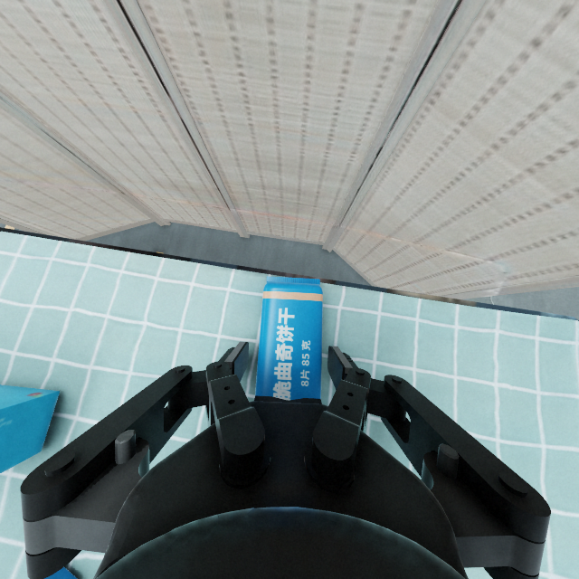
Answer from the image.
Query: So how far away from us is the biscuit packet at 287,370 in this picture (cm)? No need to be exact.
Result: 13 cm
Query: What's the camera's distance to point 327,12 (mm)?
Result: 246 mm
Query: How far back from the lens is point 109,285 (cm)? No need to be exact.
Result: 18 cm
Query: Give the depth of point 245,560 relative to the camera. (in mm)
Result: 18 mm
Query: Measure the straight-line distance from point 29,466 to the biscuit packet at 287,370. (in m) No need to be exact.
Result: 0.25 m
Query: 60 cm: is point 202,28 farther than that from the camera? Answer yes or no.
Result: No
